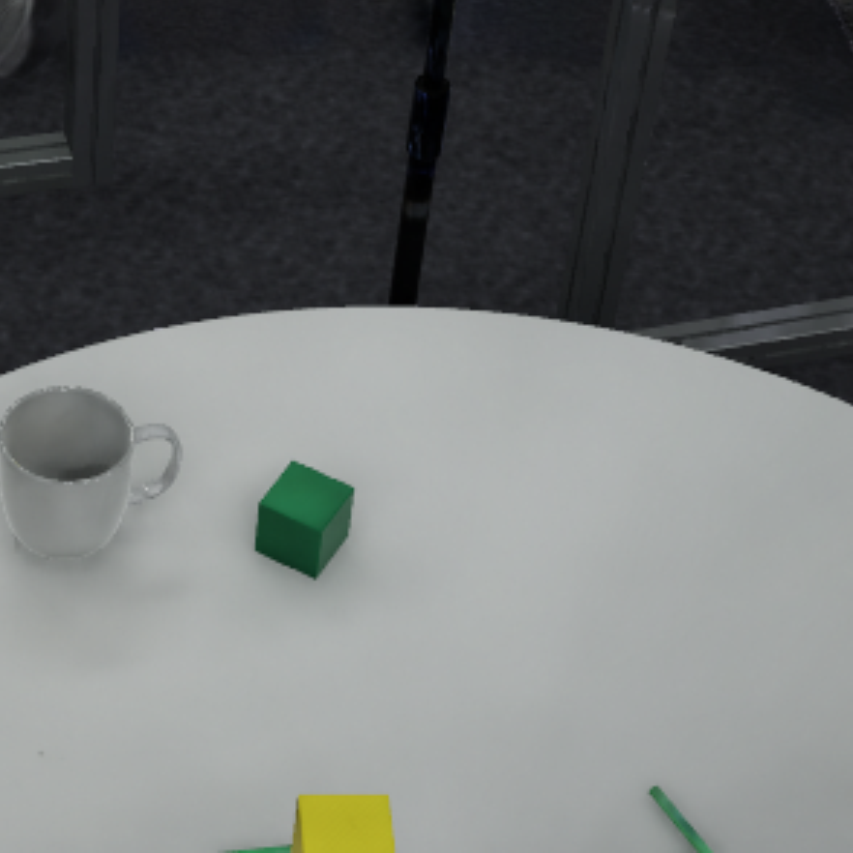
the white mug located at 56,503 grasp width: 0.1 m
